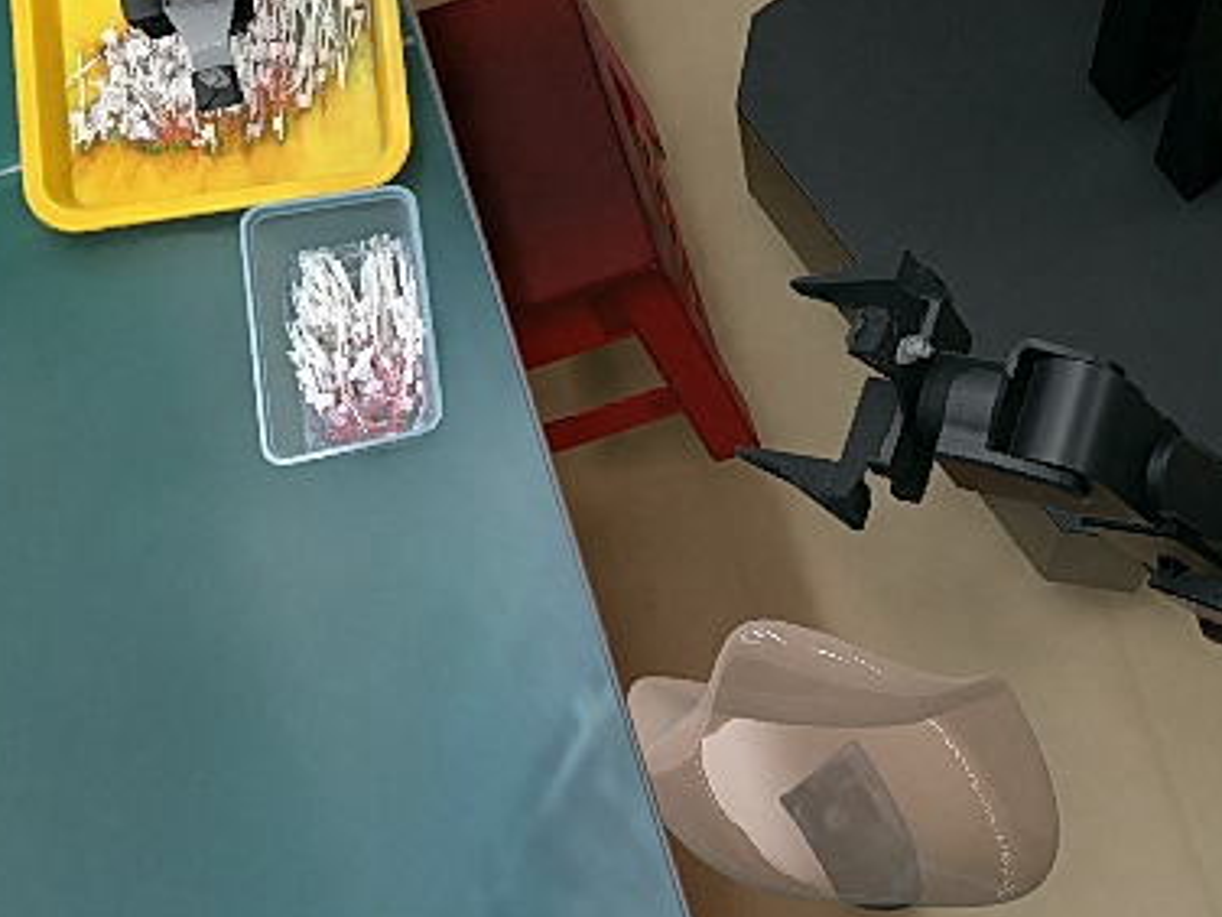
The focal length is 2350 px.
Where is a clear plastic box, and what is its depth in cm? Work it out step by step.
Position in the image: (287, 235)
Opposite edges: (323, 195), (356, 454)
Span in pixels = √((356 − 323)² + (454 − 195)²) = 261 px
Real span ≈ 17.6 cm
Depth = focal length × real span / span in pixels = 2350 × 17.6 / 261 = 158.5 cm
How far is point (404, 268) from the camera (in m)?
1.56
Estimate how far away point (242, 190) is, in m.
1.56
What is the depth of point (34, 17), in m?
1.60
